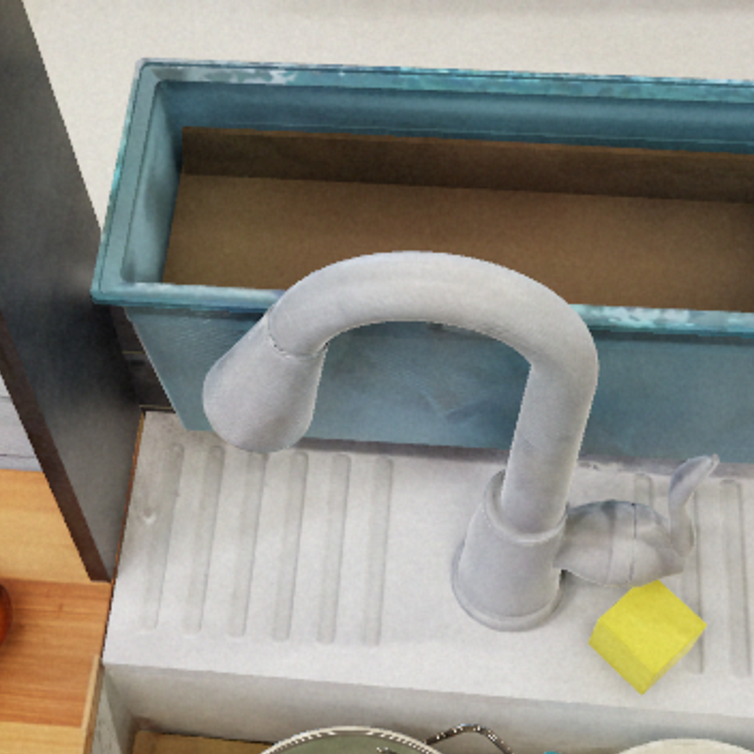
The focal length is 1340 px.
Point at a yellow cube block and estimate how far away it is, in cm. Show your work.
Position in the image: (635, 650)
Edges: (612, 666), (678, 599)
Apparent span = sqrt((678 - 612)^2 + (666 - 599)^2) = 94 px
Actual span: about 3.8 cm
Distance from the camera = focal length * actual span / apparent span = 1340 * 3.8 / 94 = 54.2 cm
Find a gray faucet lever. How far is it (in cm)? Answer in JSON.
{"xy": [605, 558], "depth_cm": 49.5}
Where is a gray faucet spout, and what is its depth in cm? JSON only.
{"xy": [562, 373], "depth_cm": 38.5}
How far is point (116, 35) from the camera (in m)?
1.489
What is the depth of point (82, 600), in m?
0.560
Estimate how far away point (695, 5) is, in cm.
146.1
